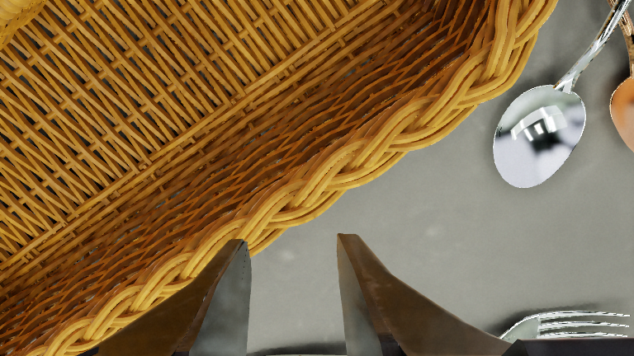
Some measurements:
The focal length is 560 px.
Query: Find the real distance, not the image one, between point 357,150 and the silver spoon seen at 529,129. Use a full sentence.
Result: The straight-line distance between point 357,150 and the silver spoon seen at 529,129 is 96 mm.
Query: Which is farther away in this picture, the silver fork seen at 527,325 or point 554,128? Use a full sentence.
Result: Checking the silver fork seen at 527,325 against point 554,128, the farther from the camera turns out to be the silver fork seen at 527,325.
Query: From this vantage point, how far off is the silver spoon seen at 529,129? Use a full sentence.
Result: The silver spoon seen at 529,129 appears at a camera distance of 234 mm.
